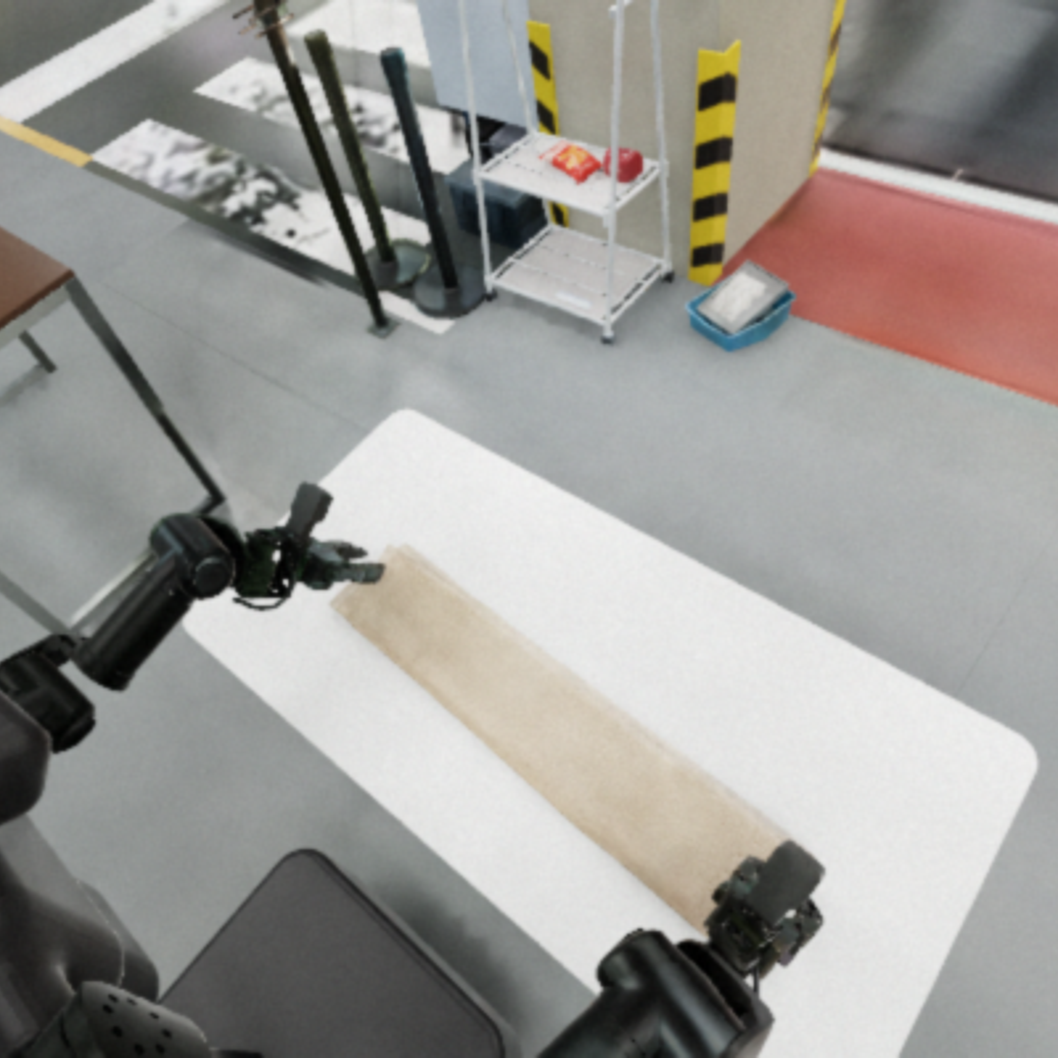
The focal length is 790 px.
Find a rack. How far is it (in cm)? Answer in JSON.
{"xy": [548, 273], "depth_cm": 290.1}
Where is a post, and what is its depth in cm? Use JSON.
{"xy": [448, 279], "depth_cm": 297.6}
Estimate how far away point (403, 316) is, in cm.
303.2
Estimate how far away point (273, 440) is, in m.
2.752
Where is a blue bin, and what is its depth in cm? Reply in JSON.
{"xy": [752, 316], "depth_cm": 261.0}
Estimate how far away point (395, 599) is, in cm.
133.2
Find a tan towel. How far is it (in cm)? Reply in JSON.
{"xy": [596, 739], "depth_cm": 113.7}
